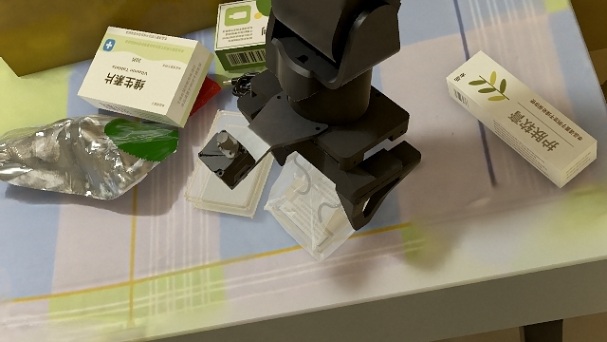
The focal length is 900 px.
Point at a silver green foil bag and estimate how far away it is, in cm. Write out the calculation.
Location: (80, 165)
Edge pixels: (82, 194), (93, 114)
Size in the image = √((93 − 82)² + (194 − 114)²) = 81 px
Physical size ≈ 6.9 cm
Distance = focal length × physical size / size in the image = 900 × 6.9 / 81 = 76.7 cm
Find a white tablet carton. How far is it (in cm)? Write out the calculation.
Location: (152, 73)
Edge pixels: (135, 116), (155, 34)
Size in the image = √((155 − 135)² + (116 − 34)²) = 84 px
Physical size ≈ 7.4 cm
Distance = focal length × physical size / size in the image = 900 × 7.4 / 84 = 79.3 cm
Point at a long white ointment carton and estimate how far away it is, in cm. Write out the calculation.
Location: (476, 88)
Edge pixels: (460, 65), (583, 169)
Size in the image = √((583 − 460)² + (169 − 65)²) = 161 px
Physical size ≈ 12.7 cm
Distance = focal length × physical size / size in the image = 900 × 12.7 / 161 = 71.0 cm
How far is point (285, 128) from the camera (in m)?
0.608
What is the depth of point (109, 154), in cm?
73.5
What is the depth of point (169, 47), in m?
0.774
